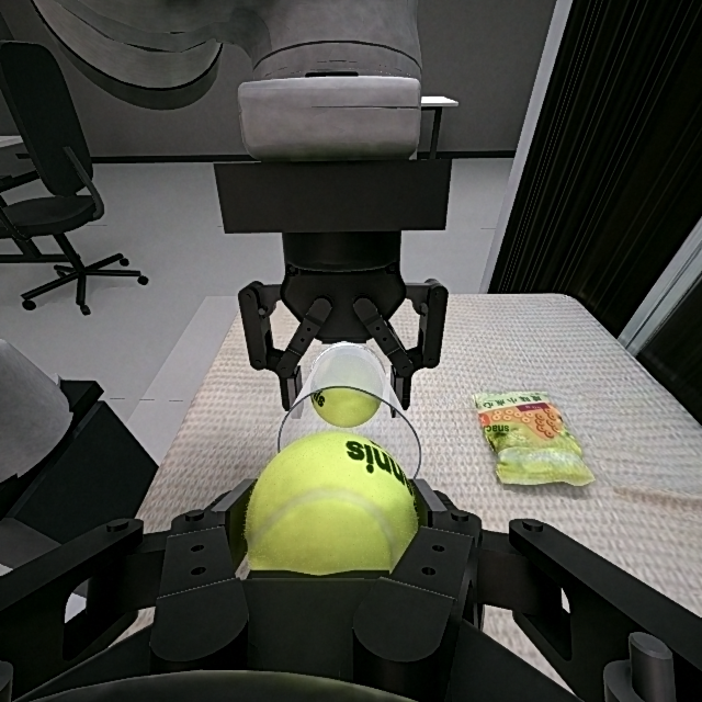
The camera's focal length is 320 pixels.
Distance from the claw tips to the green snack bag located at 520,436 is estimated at 273 mm.
